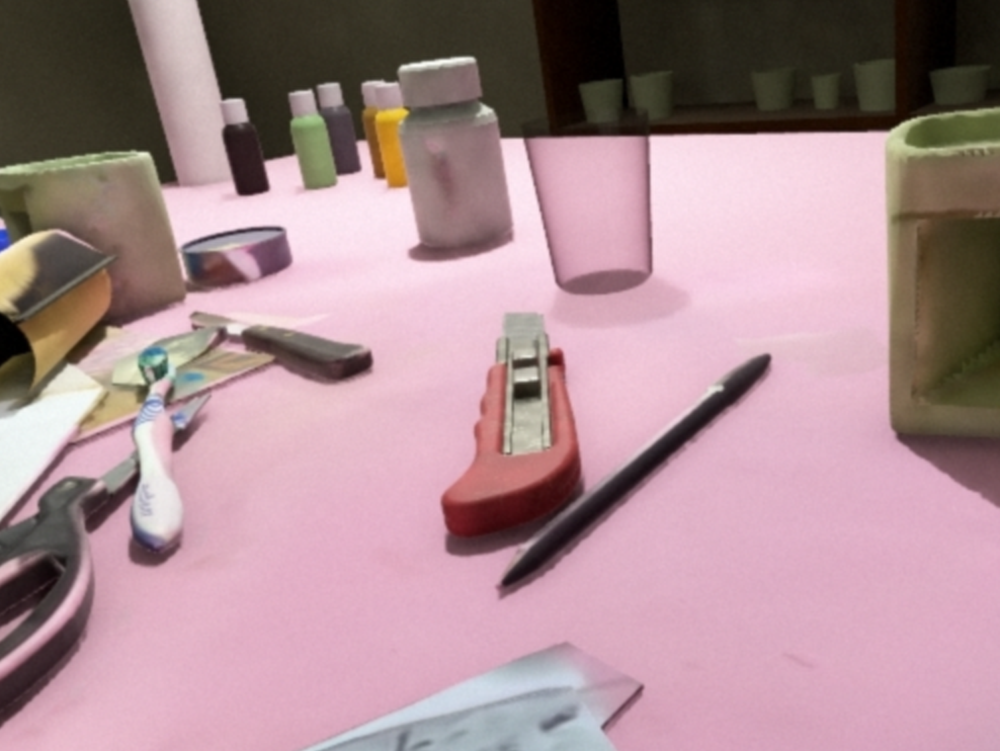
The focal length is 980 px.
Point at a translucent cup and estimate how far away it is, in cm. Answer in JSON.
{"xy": [564, 153], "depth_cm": 47.5}
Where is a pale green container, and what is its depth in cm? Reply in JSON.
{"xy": [997, 327], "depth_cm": 34.6}
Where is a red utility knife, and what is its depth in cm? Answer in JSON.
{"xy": [520, 431], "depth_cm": 33.1}
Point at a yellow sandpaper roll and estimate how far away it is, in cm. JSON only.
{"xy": [32, 307], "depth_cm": 44.9}
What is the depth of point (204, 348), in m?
0.484
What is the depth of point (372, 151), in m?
0.977
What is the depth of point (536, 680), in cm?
22.1
